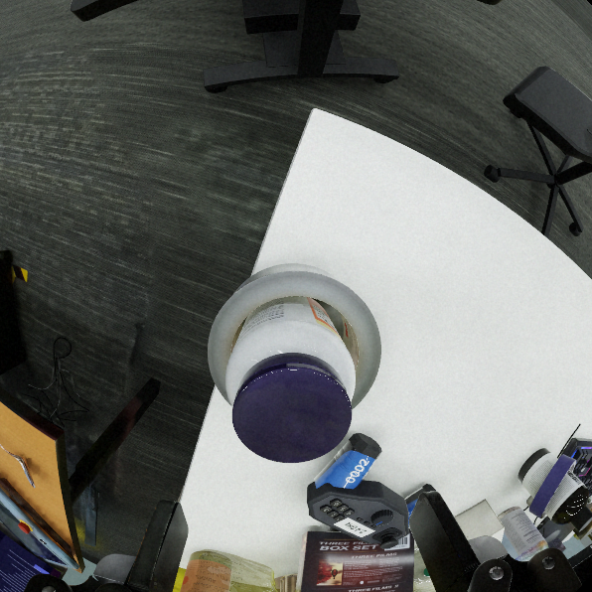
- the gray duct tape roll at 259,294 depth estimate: 159 mm
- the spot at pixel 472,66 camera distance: 804 mm
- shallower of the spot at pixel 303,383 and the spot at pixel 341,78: the spot at pixel 303,383
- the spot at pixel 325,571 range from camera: 217 mm
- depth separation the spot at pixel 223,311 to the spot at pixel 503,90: 667 mm
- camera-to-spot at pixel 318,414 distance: 108 mm
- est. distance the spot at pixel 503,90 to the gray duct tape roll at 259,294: 1443 mm
